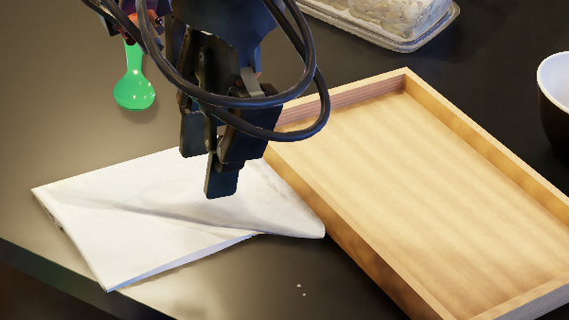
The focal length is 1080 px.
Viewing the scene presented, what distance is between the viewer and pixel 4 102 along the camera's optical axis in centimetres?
89.0

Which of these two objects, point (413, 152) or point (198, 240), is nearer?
point (198, 240)

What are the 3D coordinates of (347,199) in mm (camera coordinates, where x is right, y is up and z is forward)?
(49, -31, 838)

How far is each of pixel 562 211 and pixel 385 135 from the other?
0.160 metres

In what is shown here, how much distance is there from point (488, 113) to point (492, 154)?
8.8 cm

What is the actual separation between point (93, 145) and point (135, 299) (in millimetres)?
173

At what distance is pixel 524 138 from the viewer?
3.114 ft

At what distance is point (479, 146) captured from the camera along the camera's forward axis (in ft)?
2.973

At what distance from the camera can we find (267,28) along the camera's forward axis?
2.103 feet

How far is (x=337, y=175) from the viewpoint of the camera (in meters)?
0.860

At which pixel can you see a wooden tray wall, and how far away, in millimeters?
(550,297), 766 millimeters

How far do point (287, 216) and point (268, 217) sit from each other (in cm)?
1.5

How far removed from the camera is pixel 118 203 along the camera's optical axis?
795mm

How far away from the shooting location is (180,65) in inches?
27.42

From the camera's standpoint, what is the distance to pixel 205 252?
0.777m

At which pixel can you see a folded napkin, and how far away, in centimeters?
[166, 216], 79.6 centimeters

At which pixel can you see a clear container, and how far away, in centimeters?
(394,15), 102.5 centimeters

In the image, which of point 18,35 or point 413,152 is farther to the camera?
point 18,35

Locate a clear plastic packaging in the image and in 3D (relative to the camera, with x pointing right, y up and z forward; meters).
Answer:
(365,30), at (0.079, 0.126, 1.044)

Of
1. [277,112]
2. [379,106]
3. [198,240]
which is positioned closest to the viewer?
[277,112]

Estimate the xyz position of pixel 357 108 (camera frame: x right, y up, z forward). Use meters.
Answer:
(0.064, 0.045, 0.938)
